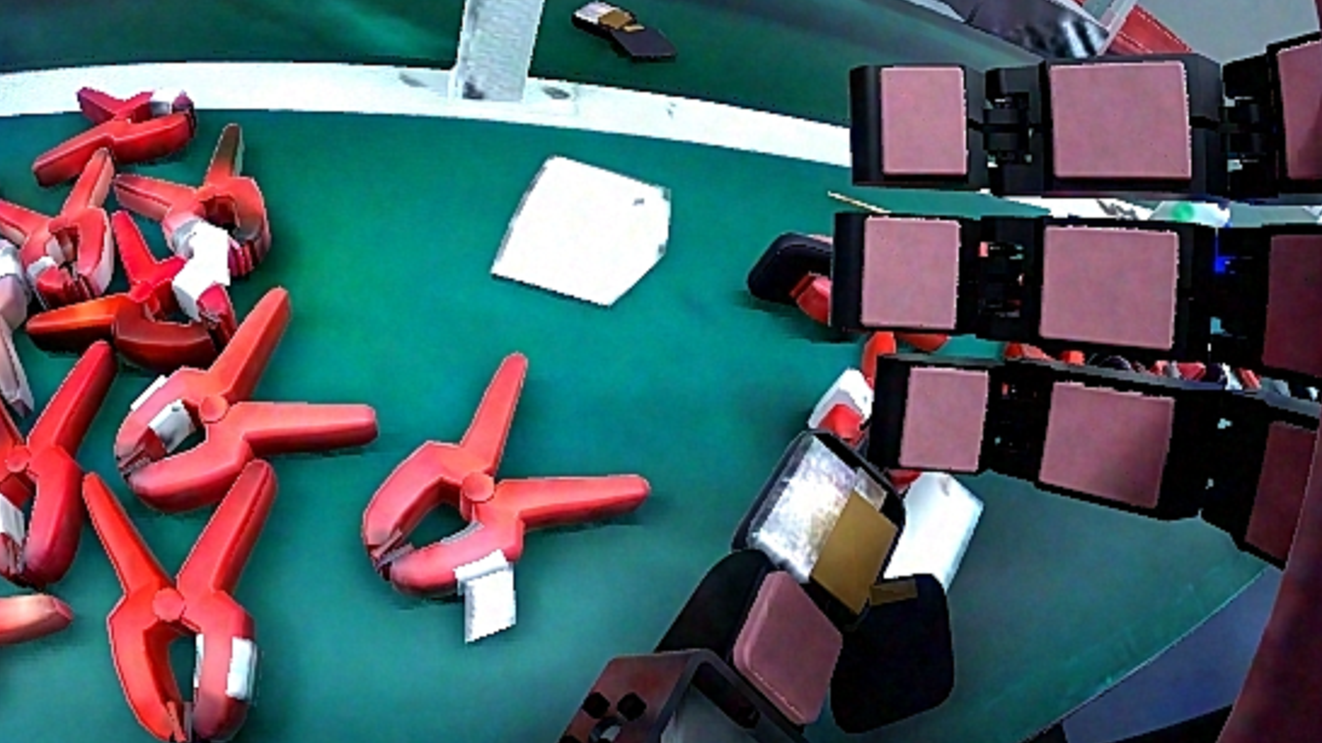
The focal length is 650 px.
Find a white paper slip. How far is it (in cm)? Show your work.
Position in the image: (570, 204)
Endpoints: (516, 211), (665, 253)
Size in the image = √((665 − 516)² + (253 − 211)²) = 155 px
True size ≈ 6.5 cm
Distance = focal length × true size / size in the image = 650 × 6.5 / 155 = 27.3 cm
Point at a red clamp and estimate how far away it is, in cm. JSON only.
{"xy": [8, 545], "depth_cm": 10.2}
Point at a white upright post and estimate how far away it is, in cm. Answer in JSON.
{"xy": [492, 6], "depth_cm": 26.4}
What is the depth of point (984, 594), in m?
0.212
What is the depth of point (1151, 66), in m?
0.097
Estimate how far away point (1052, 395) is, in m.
0.127
